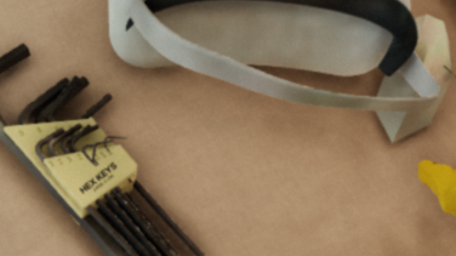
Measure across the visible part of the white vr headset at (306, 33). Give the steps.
Physical size ~ 18.7 cm
Endpoints: (109, 33), (418, 33)
Size in the image = 418 - 109 = 309 px
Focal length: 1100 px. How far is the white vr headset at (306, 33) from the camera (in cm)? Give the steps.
Depth = focal length * physical size / size in the image = 1100 * 18.7 / 309 = 66.6 cm
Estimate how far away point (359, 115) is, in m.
0.716
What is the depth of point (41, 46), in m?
0.718
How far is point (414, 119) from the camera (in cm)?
70.2
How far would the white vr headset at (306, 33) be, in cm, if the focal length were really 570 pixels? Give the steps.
Depth = focal length * physical size / size in the image = 570 * 18.7 / 309 = 34.5 cm
